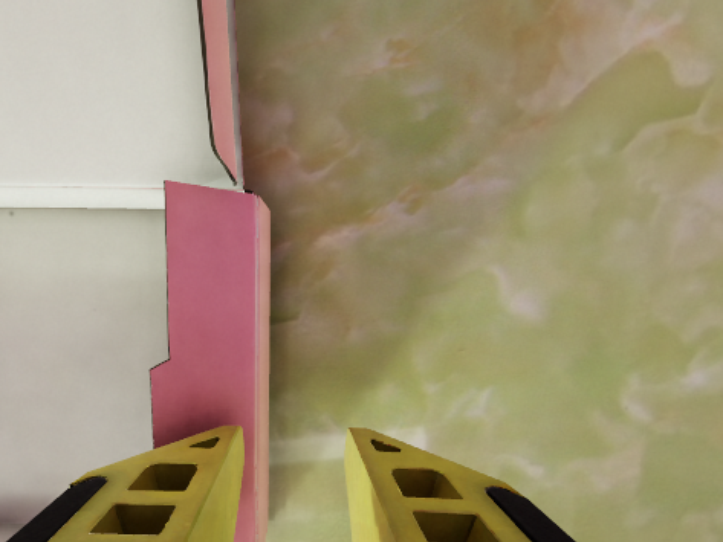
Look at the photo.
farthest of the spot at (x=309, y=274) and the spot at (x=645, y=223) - the spot at (x=645, y=223)
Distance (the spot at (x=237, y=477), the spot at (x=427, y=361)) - 8.6 cm
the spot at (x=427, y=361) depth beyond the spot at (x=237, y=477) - 6.6 cm
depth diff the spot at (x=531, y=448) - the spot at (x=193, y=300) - 7.1 cm
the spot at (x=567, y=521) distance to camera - 15.3 cm
